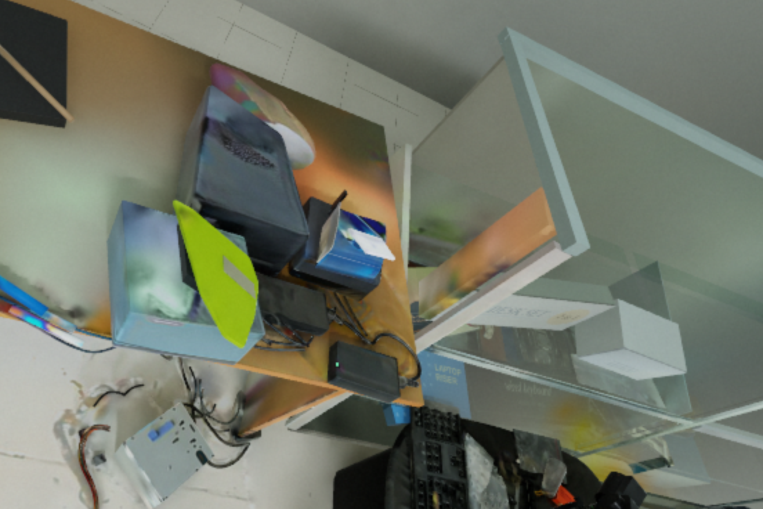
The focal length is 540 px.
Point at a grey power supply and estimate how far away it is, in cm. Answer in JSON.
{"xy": [174, 451], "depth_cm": 122.6}
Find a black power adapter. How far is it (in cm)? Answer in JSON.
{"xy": [373, 375], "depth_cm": 80.0}
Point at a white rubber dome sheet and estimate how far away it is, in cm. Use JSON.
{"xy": [480, 462], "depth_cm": 118.3}
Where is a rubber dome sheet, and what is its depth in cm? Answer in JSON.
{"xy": [498, 497], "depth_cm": 115.6}
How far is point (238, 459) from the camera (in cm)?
139.4
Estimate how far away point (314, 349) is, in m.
0.815
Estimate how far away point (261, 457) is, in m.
1.439
